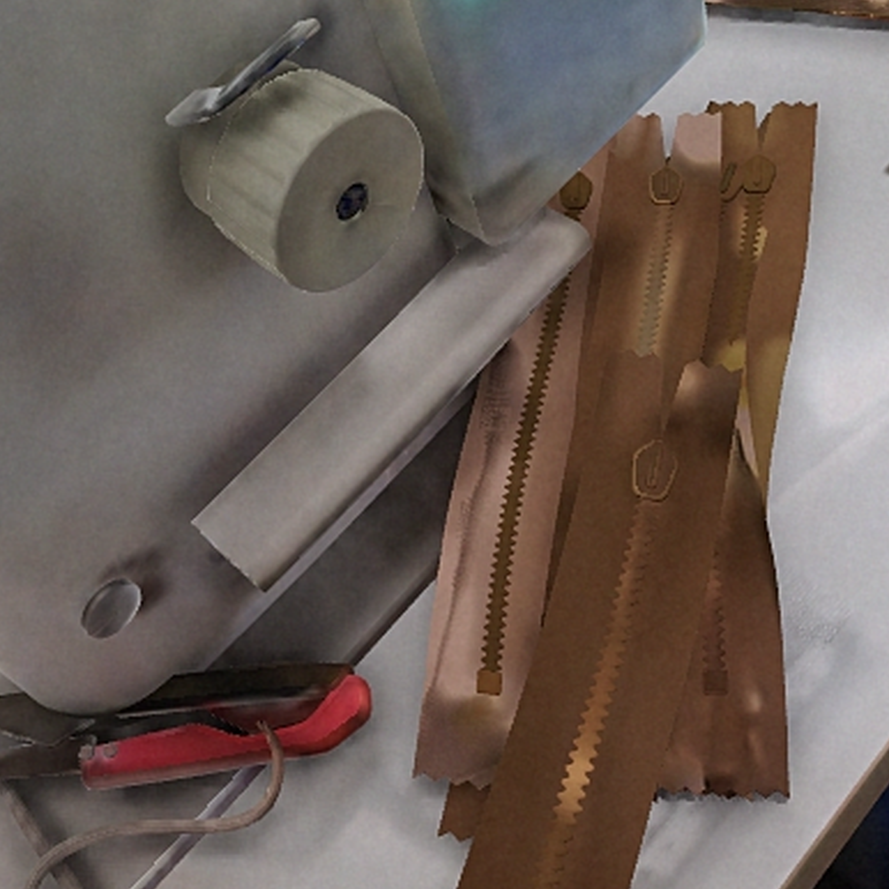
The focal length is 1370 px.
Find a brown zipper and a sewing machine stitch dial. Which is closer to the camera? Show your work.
Brown zipper: pixel (604, 710), depth ≈ 27.4 cm
Sewing machine stitch dial: pixel (247, 166), depth ≈ 24.4 cm
Depths: 24.4 < 27.4
Answer: sewing machine stitch dial
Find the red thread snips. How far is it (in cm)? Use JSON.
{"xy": [298, 717], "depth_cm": 33.4}
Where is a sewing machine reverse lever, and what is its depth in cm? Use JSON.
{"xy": [318, 459], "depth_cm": 29.6}
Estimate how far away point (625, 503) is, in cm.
29.8
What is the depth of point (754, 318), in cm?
37.3
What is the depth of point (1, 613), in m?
0.292
